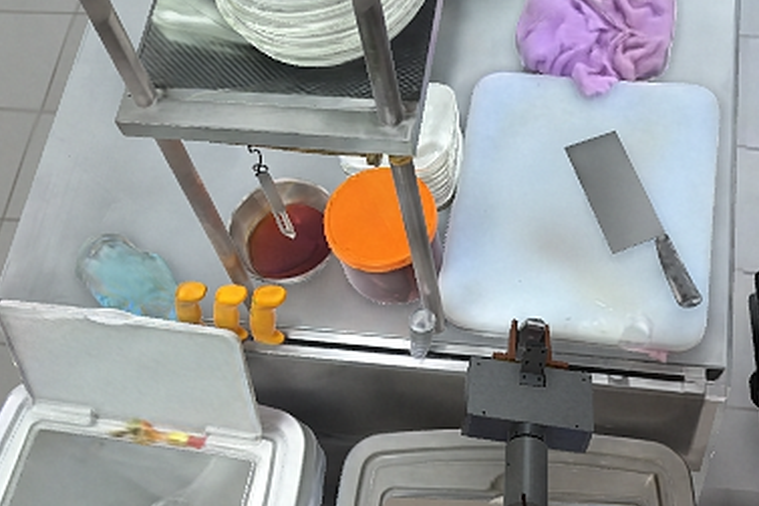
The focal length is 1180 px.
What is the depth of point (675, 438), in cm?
164.7
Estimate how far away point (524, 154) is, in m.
1.656
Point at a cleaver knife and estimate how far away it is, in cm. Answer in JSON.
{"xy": [621, 210], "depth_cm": 158.2}
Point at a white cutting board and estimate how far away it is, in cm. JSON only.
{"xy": [502, 236], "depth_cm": 159.6}
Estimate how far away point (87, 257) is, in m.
1.633
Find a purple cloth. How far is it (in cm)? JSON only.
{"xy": [621, 21], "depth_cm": 173.6}
